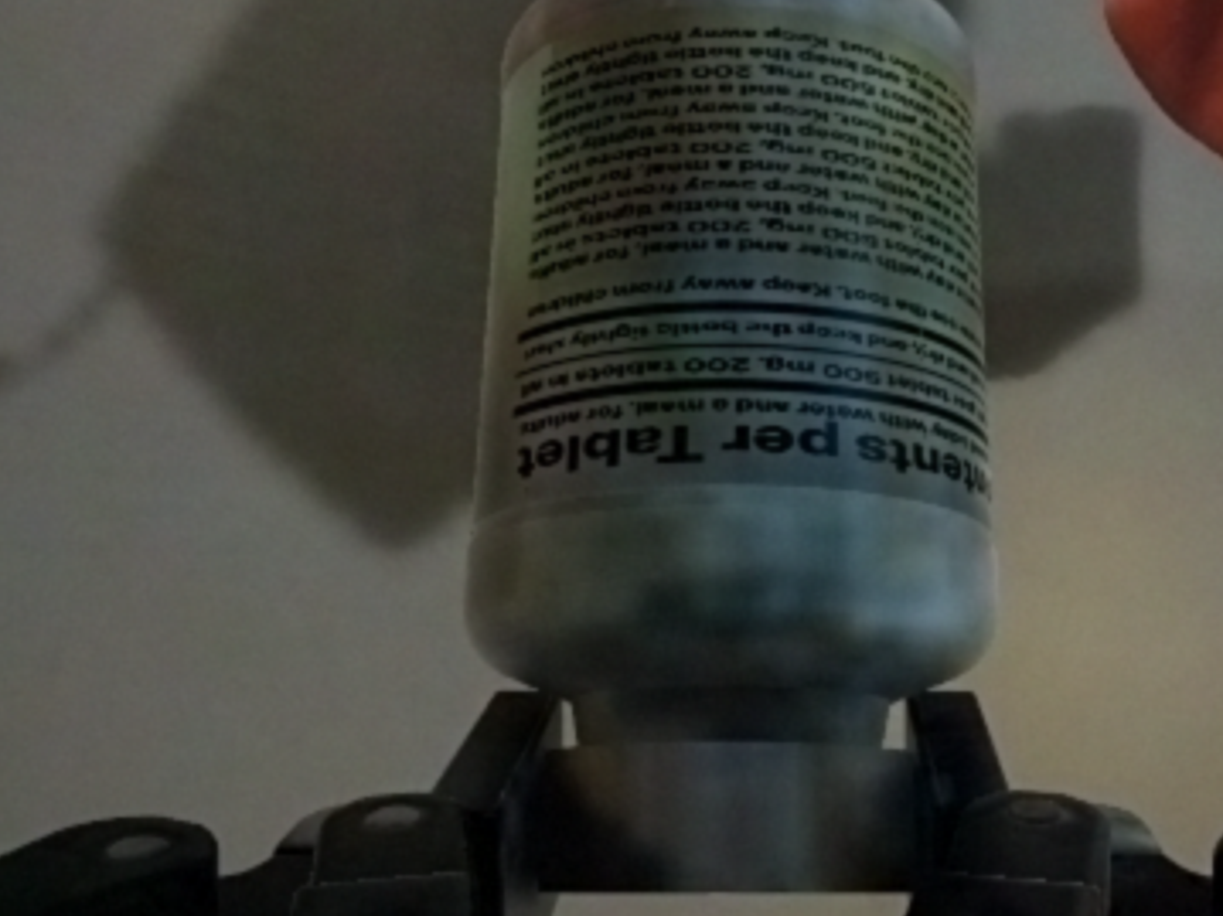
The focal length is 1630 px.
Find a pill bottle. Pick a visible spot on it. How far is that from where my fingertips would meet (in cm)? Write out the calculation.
Where the fingertips would meet: at (734, 783), depth ≈ 17.4 cm
Pill bottle: at (679, 420), depth ≈ 15.1 cm
Forward = object depth - fingertip depth = 15.1 - 17.4 = -2.3 cm
Right of the fingertips ≈ -0.4 cm
Down from the fingertips ≈ -4.1 cm
Distance = √(forward² + right² + down²) = √((-2.3)² + (-0.4)² + (-4.1)²) = 4.7 cm
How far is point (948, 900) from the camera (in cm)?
10.3
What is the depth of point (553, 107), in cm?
17.1
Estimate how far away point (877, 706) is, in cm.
16.1
